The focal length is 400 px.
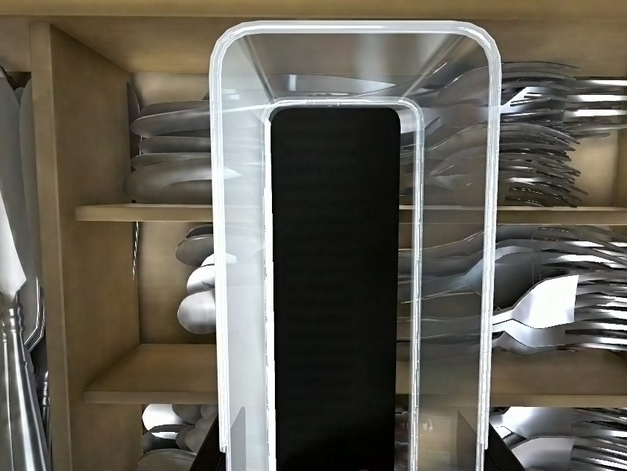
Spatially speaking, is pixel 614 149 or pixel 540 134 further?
pixel 614 149

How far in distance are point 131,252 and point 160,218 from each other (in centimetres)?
5.4

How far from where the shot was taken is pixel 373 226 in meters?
0.14

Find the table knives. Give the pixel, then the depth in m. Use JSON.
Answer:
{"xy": [18, 417], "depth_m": 0.175}

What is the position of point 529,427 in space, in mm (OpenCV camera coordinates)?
(90, 80, 165)

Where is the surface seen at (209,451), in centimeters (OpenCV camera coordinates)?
(-2.3, 4.8, 9.0)

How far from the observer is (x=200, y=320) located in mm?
181

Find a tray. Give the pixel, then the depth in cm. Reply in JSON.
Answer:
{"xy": [337, 271], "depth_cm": 13.8}

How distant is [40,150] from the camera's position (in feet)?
0.45

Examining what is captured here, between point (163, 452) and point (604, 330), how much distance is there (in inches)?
8.04

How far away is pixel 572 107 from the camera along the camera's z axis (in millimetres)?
180

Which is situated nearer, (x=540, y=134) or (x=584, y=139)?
(x=540, y=134)

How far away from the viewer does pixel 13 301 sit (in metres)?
0.17

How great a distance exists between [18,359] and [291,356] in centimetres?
12.2

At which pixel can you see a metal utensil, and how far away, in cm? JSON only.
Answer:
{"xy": [200, 168], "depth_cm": 16.9}

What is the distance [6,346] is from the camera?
17.4cm

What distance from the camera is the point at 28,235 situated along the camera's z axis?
0.17m

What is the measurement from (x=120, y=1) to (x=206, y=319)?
12.3 centimetres

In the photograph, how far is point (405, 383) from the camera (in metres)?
0.15

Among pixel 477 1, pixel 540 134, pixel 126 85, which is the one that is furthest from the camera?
pixel 126 85
